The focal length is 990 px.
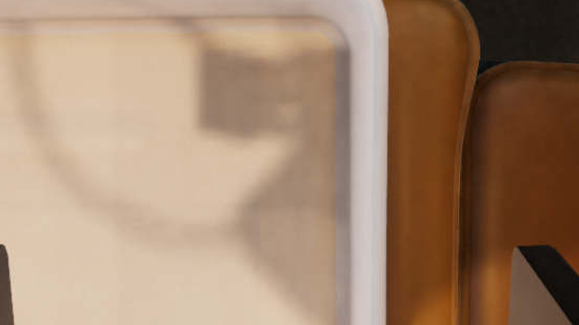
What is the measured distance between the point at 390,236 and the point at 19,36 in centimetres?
18.4

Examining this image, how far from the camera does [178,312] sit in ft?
1.45

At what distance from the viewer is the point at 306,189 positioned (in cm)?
43.2

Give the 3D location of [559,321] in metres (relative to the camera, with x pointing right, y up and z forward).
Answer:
(0.037, -0.022, 0.137)

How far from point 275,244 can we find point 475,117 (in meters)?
0.10

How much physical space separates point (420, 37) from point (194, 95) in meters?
0.10

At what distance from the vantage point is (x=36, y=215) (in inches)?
17.41

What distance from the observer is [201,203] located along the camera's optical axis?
43.7cm

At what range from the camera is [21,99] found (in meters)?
0.44

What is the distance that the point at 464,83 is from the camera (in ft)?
1.42

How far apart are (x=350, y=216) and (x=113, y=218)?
4.16 inches

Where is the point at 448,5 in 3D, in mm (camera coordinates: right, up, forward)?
(69, 68, 436)

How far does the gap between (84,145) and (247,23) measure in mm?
90

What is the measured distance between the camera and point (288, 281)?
436mm

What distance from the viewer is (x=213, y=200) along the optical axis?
0.44 metres

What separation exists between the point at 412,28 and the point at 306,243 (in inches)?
4.06

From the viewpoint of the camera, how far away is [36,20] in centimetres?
42.9

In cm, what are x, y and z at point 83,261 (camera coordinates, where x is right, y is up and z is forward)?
(-9.2, -4.4, 44.3)
